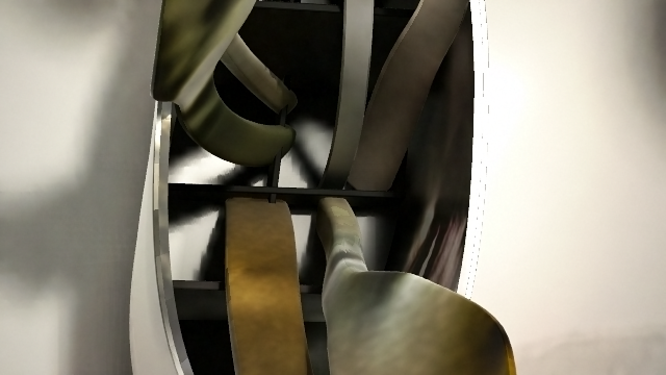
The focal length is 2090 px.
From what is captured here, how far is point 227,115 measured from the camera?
2.317ft

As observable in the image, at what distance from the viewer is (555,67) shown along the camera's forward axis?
81.5 cm

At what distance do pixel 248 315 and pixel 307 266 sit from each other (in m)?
0.145

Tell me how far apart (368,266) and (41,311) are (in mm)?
124

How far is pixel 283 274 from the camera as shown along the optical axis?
67.8 cm

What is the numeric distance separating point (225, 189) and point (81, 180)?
59 mm

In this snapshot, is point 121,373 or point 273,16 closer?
point 273,16

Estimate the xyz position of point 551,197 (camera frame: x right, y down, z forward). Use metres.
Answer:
(0.084, 0.004, 0.806)

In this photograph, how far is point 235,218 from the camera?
74.1cm

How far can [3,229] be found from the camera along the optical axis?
783mm

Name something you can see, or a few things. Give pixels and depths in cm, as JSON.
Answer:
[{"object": "wooden turner", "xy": [264, 236], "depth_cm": 71.6}]

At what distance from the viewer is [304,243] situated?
78.7cm

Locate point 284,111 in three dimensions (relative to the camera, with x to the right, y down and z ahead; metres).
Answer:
(-0.018, -0.028, 0.777)

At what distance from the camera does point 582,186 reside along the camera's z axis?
808 mm

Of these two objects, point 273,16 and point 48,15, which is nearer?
point 273,16

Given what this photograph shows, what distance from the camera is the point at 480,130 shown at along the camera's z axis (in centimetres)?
67.5

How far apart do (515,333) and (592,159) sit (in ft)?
0.245
